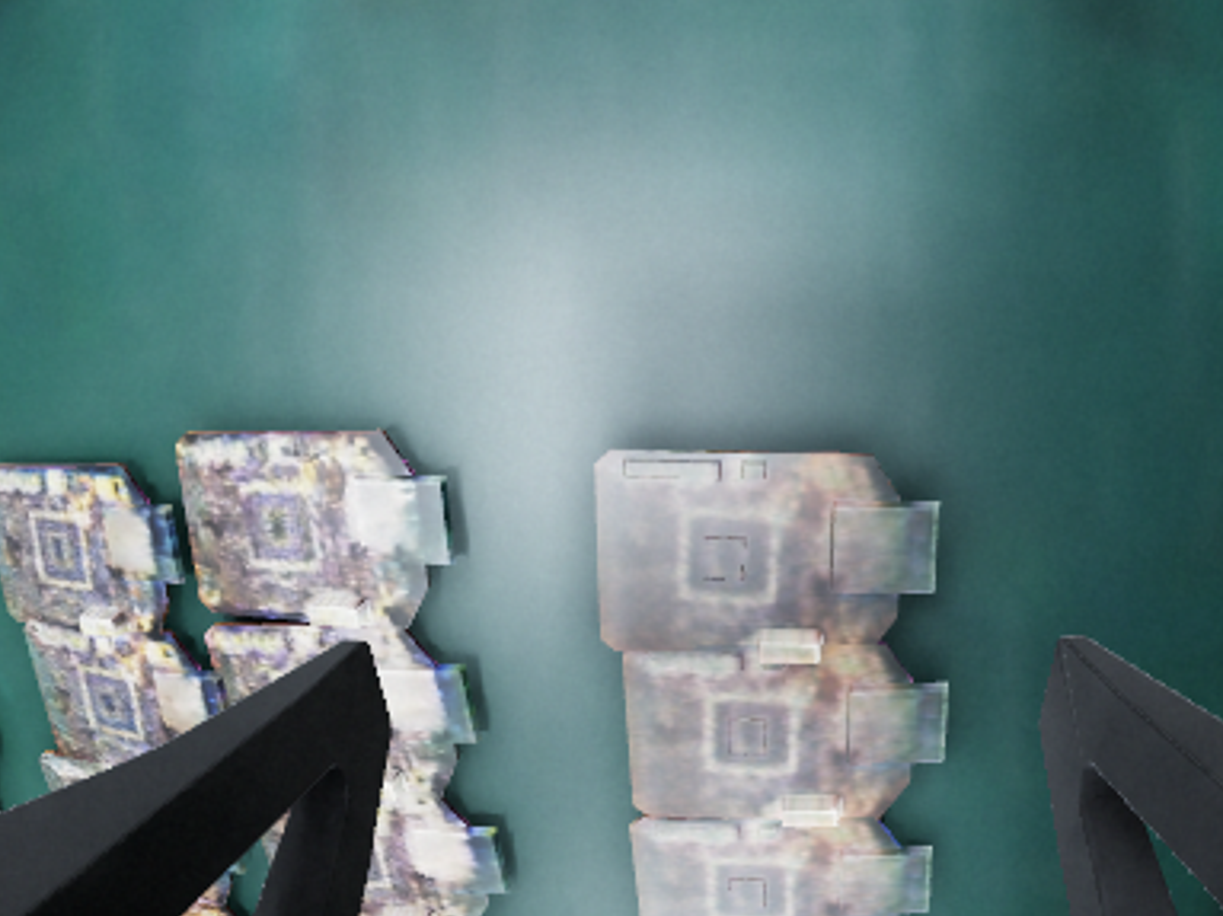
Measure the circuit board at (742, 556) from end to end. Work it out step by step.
Actual size ≈ 6.2 cm
Edge pixels: (597, 556), (934, 556)
Size in pixels = 934 − 597 = 337 px
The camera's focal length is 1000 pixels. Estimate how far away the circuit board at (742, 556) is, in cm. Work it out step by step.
Depth = focal length × actual size / size in pixels = 1000 × 6.2 / 337 = 18.4 cm
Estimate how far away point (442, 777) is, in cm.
19.1
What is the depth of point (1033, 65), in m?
0.17
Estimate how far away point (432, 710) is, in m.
0.19
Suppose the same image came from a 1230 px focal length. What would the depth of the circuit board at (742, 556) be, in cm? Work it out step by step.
Depth = focal length × actual size / size in pixels = 1230 × 6.2 / 337 = 22.6 cm
